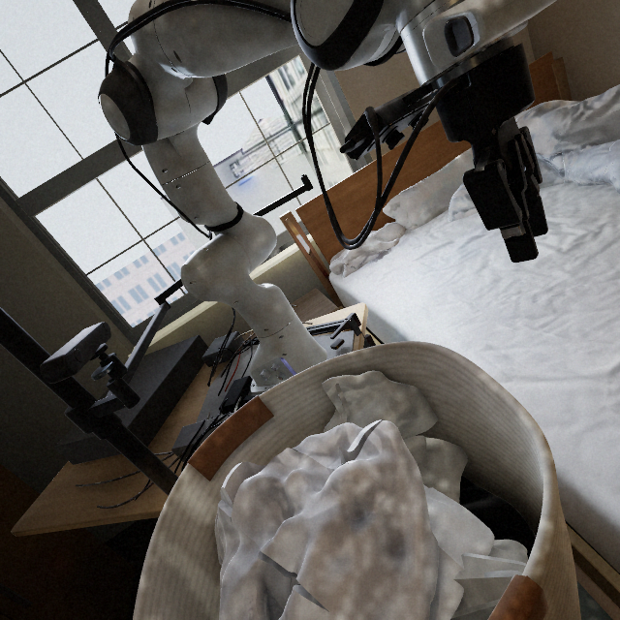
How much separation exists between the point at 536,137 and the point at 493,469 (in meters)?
1.39

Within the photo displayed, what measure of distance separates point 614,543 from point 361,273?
122.4 centimetres

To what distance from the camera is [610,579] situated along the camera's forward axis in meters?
0.59

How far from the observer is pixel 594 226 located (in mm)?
1063

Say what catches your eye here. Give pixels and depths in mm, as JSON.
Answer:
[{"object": "crumpled bedding", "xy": [384, 243], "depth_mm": 1683}]

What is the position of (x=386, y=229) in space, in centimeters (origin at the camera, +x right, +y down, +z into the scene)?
(34.8, -37.0, 172.5)

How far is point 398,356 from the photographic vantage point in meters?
0.50

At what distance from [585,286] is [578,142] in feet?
2.25

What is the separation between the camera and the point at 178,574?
429 mm

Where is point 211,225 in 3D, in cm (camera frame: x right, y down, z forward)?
(-21.3, -18.3, 81.6)

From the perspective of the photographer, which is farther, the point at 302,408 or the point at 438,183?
the point at 438,183

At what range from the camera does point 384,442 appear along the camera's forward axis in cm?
35.5

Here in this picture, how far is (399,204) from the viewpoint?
5.597ft

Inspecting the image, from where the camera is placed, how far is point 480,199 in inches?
12.38

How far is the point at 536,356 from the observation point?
0.80 meters

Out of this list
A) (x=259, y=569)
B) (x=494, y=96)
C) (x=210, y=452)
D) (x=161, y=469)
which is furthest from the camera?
(x=161, y=469)

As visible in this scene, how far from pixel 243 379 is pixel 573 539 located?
2.634 feet

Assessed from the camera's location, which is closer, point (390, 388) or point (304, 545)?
point (304, 545)
